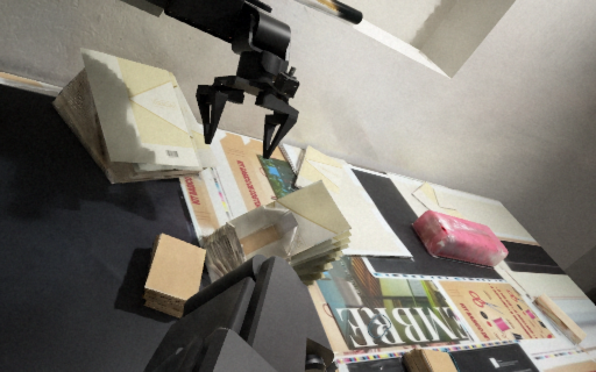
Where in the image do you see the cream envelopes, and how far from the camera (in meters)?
(115, 85), 0.767 meters

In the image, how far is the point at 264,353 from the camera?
0.208 metres

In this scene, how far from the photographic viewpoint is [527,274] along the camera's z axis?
1442mm

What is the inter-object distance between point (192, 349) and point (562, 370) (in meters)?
1.226

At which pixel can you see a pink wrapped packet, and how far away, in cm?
(435, 224), 118.1 cm

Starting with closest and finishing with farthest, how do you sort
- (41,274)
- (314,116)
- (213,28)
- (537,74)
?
(41,274), (213,28), (314,116), (537,74)

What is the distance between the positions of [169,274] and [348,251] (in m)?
0.446

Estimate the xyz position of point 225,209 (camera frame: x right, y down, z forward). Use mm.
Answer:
(-136, 45, 853)

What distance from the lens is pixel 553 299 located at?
140.5 cm

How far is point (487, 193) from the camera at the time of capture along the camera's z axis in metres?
1.829

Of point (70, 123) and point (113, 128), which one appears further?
point (70, 123)

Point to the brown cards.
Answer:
[176, 259]

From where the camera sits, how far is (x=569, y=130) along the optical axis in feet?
5.673

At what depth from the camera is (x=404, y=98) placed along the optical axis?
125.4 centimetres

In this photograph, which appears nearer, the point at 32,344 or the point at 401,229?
the point at 32,344

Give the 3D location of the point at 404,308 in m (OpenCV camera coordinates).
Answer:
(0.217, 0.251, 0.930)

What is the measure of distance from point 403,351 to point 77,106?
0.722m

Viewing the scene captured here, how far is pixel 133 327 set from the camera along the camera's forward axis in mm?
573

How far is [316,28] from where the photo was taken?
3.256 ft

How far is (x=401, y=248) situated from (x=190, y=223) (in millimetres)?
539
